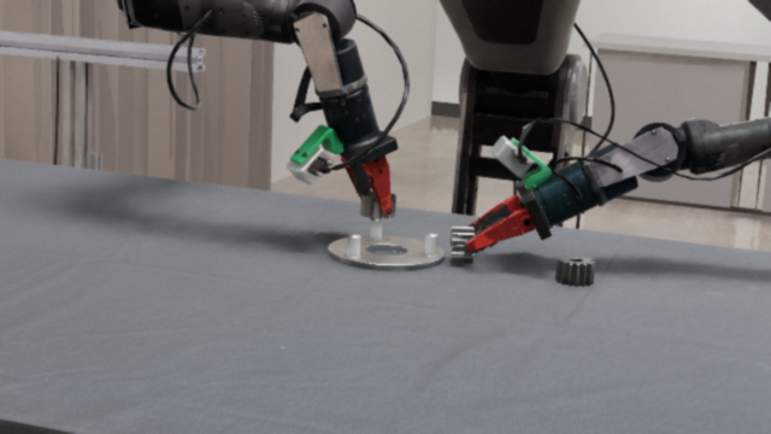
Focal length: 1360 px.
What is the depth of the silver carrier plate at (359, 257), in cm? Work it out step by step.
True span ≈ 13.2 cm
Opposite edges: (330, 244), (438, 244)
Span in the image = 438 − 330 = 108 px
Depth = focal length × true span / span in the image = 1360 × 13.2 / 108 = 166.2 cm
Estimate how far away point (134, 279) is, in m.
1.461
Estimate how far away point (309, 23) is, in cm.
152.6
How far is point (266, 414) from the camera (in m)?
1.098
